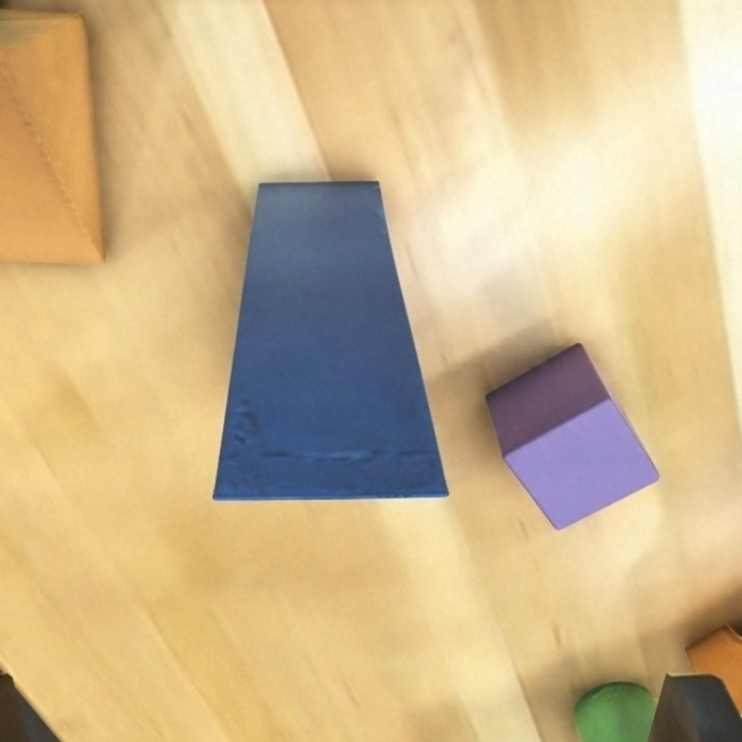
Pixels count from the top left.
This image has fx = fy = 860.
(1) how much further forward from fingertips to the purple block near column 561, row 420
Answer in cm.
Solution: 13.0 centimeters
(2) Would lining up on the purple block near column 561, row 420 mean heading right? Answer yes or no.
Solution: yes
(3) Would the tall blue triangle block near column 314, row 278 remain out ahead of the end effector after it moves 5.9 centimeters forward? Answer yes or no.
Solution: yes
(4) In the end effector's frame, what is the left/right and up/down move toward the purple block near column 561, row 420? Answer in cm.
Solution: right 6.9 centimeters, down 4.1 centimeters
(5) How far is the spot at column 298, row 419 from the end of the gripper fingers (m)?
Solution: 0.039 meters
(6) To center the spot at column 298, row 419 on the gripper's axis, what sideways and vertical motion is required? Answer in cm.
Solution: left 0.7 centimeters, up 1.9 centimeters
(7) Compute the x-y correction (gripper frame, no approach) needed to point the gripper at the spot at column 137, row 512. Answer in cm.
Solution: left 7.3 centimeters, down 10.2 centimeters
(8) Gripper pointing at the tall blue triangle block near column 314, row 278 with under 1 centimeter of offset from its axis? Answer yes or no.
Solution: no
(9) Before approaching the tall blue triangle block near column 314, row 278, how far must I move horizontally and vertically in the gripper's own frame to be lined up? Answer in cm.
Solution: left 0.5 centimeters, up 2.0 centimeters
